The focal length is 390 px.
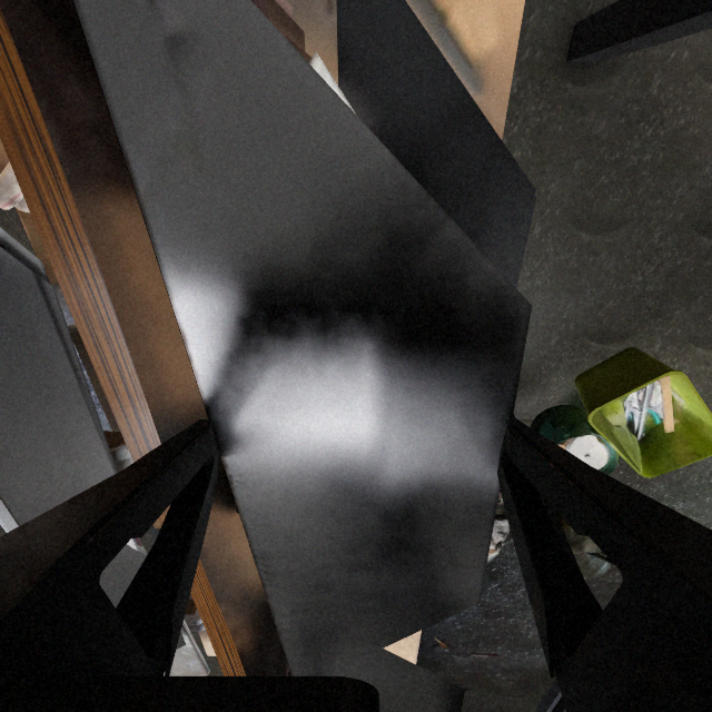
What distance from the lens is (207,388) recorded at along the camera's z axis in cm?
11.5

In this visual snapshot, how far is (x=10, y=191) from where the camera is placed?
0.181 m

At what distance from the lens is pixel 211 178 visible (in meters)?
0.086

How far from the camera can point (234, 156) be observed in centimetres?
8.3

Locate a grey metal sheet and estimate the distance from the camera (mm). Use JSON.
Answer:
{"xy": [50, 289], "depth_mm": 182}

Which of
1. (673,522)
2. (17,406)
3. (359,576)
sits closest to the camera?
(673,522)

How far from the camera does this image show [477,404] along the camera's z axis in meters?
0.113

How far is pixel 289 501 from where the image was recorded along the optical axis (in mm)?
138

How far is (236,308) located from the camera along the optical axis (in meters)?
0.101

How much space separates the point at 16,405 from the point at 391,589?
0.225m

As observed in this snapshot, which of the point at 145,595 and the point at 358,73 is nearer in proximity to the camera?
the point at 145,595

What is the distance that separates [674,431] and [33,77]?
1033mm

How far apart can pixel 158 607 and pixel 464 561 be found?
10.7 cm

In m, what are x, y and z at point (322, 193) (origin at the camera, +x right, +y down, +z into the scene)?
(-0.007, -0.036, 0.086)

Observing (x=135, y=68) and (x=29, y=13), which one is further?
(x=29, y=13)

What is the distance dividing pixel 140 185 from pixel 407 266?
0.208 ft

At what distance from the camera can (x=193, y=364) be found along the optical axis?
4.37 inches

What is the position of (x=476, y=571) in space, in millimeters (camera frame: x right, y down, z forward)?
(48, 85, 153)
